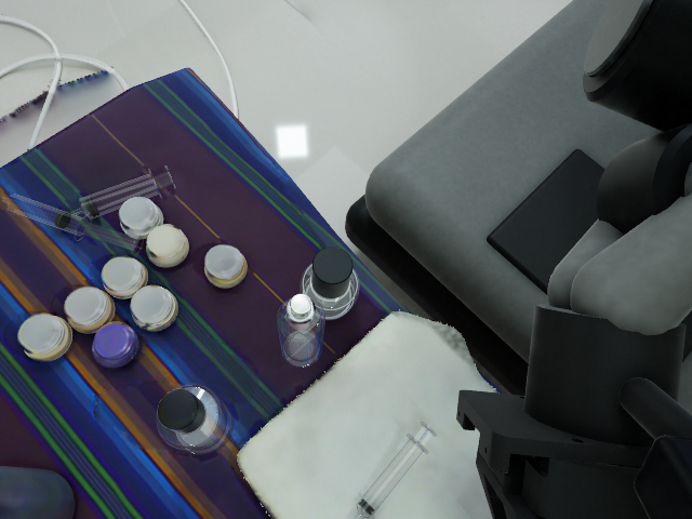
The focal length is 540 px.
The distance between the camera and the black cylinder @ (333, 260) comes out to 36.9 cm.
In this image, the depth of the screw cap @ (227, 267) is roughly 41.9 cm.
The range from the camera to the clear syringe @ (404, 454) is 37.4 cm.
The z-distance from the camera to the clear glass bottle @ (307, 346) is 35.4 cm.
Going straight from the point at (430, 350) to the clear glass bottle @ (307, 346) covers 10.9 cm.
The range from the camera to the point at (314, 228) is 45.5 cm.
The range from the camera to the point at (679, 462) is 14.2 cm.
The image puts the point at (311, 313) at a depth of 33.0 cm.
